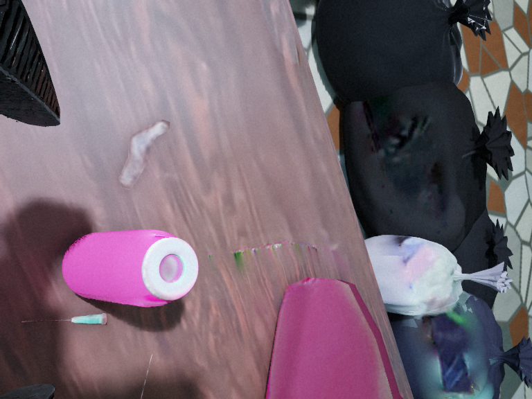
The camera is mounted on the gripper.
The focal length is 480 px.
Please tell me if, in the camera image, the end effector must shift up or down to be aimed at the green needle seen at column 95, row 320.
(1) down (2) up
1
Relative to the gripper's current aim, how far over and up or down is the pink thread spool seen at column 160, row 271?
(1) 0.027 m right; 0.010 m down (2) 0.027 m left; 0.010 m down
1
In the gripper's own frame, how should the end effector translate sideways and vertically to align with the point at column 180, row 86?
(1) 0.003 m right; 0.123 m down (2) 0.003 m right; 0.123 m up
2
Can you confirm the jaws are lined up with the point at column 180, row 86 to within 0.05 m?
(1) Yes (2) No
2
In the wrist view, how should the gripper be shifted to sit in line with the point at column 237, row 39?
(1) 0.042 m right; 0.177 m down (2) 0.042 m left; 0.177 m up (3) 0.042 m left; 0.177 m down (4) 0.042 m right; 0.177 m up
4
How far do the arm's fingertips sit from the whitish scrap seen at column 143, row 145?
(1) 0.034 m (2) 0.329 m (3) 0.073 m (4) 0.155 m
4
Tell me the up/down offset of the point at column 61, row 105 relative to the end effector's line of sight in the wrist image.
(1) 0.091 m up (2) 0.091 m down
1
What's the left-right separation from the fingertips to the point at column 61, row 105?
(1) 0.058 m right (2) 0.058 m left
2
